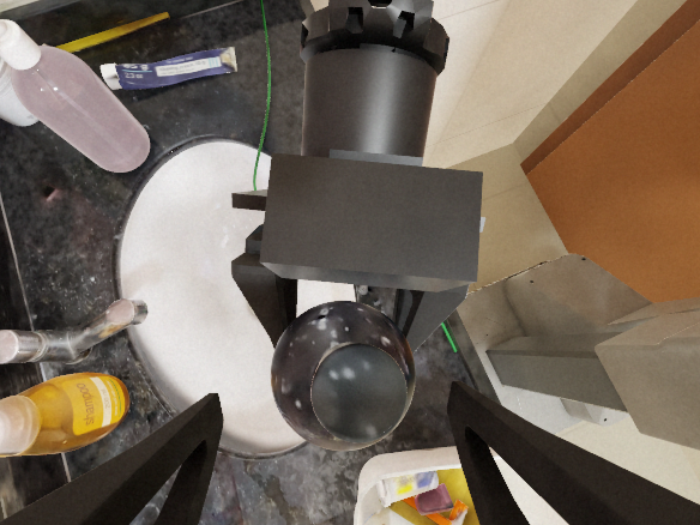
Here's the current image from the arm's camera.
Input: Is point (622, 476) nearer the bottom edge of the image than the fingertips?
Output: yes
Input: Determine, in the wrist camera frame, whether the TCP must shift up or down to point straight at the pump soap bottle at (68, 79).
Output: up
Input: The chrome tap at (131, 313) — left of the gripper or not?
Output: yes
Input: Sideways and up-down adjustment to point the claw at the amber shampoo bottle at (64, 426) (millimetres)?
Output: left by 229 millimetres, down by 134 millimetres
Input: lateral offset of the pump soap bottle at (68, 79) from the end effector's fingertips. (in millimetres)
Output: left by 247 millimetres
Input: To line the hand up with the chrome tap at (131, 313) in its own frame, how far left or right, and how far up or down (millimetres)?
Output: left by 198 millimetres, down by 67 millimetres
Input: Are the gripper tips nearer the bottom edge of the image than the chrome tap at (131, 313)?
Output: yes
